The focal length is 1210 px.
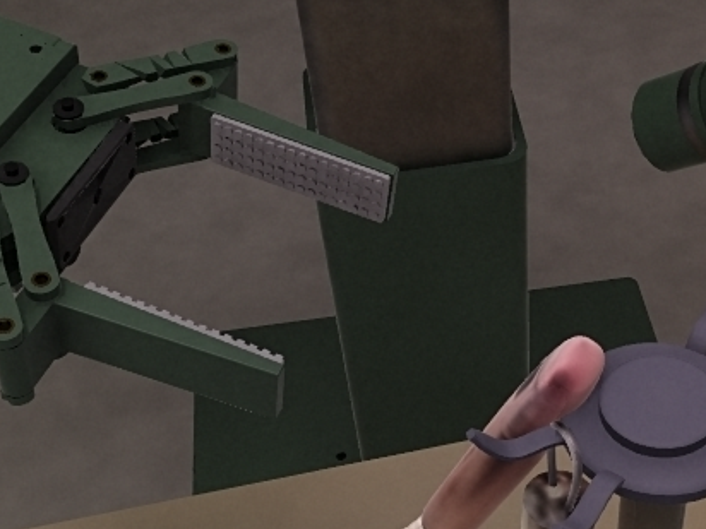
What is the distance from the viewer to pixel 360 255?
33.56 inches

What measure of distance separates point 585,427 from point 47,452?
158.8 cm

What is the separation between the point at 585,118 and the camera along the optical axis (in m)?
2.22

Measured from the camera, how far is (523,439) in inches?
12.20

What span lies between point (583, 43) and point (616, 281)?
40.59 inches

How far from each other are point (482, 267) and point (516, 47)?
1.61 meters

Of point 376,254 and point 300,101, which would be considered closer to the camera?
point 376,254

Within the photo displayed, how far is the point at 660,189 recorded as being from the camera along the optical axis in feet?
6.76

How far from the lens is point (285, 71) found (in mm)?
2434

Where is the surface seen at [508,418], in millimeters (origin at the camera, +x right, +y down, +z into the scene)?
(43, 42, 330)

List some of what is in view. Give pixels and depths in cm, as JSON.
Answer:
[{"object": "white wire whisk", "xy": [468, 514], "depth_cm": 36.7}]

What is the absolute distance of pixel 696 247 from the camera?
6.401ft

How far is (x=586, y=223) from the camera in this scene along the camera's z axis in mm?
2020

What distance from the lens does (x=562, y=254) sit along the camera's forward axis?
1.97m

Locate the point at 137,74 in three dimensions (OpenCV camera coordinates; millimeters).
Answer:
(-75, -66, 433)

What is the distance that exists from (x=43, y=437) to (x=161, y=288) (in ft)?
1.10

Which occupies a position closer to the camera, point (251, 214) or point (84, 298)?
point (84, 298)

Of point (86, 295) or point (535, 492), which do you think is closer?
point (535, 492)
